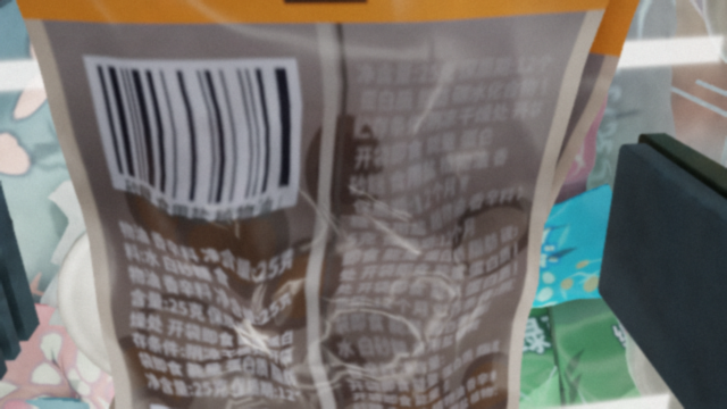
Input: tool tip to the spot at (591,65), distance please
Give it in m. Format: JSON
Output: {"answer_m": 0.047}
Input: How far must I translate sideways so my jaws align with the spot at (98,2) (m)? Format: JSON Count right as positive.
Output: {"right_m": -0.026}
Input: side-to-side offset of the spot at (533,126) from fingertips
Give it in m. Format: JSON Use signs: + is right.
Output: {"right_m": 0.030}
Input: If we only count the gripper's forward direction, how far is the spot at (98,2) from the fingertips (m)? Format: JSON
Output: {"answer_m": 0.007}
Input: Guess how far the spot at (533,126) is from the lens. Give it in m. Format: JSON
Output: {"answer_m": 0.086}
